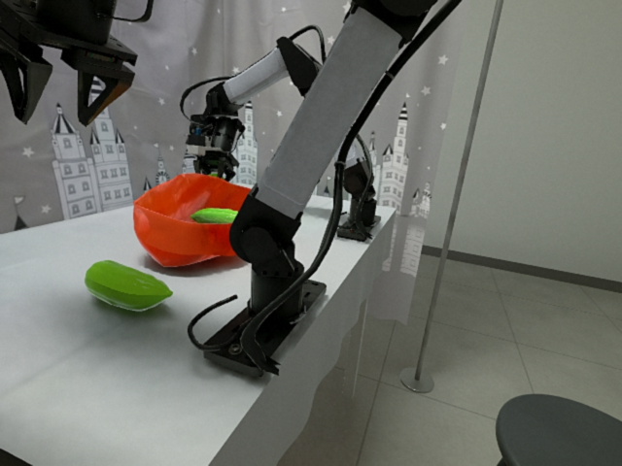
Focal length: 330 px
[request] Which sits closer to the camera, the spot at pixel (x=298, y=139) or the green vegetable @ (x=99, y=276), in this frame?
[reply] The spot at pixel (x=298, y=139).
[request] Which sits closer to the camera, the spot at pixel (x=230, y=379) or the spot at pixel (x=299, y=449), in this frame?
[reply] The spot at pixel (x=230, y=379).
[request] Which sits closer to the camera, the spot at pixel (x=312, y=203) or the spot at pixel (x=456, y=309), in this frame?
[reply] The spot at pixel (x=312, y=203).
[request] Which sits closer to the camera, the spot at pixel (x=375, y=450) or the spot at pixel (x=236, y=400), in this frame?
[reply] The spot at pixel (x=236, y=400).
